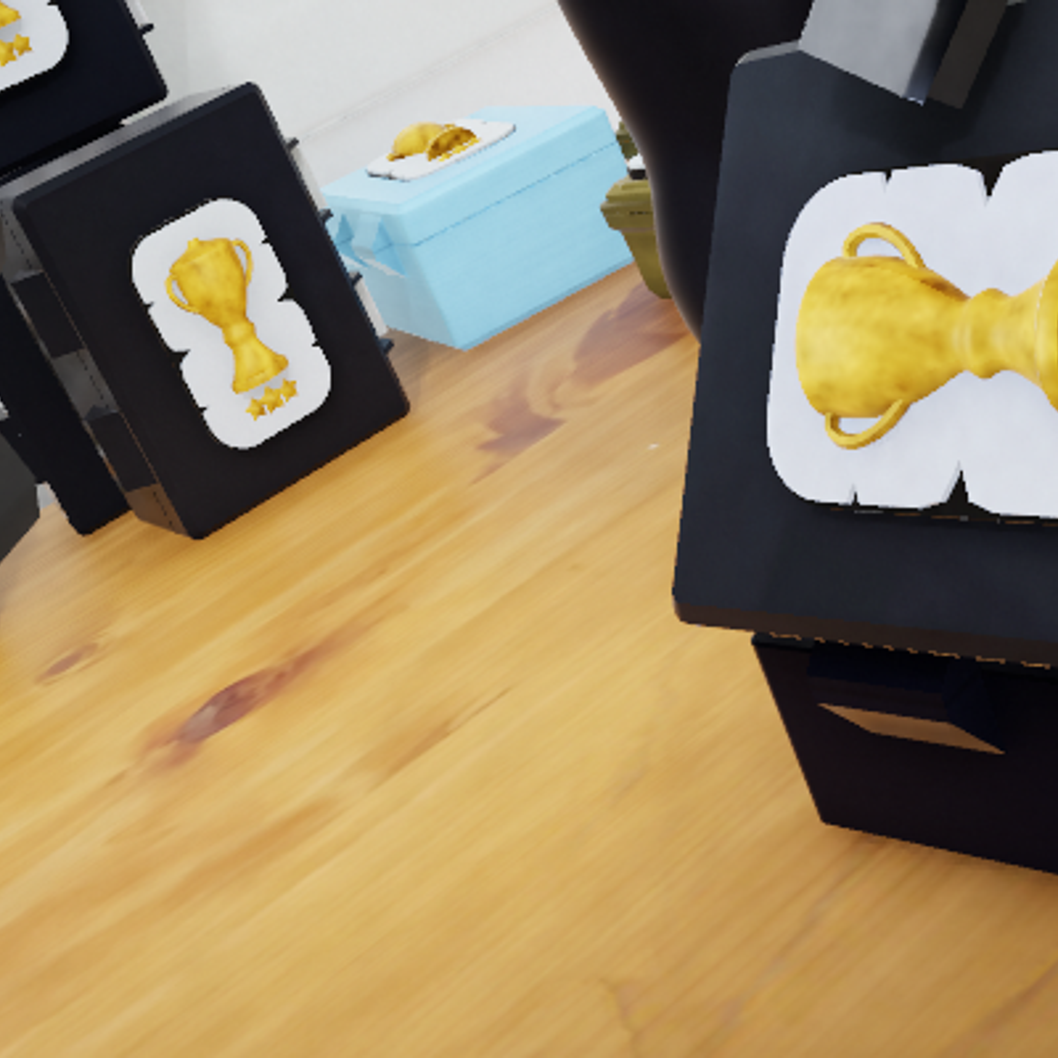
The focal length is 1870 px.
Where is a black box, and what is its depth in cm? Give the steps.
Pixel: (175, 355)
Opposite edges: (108, 132), (296, 482)
Apparent span = sqrt((296 - 108)^2 + (482 - 132)^2) = 397 px
Physical span: about 12.3 cm
Depth = focal length * physical span / apparent span = 1870 * 12.3 / 397 = 57.9 cm
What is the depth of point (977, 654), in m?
0.244
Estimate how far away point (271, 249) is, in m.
0.590
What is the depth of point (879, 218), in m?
0.255
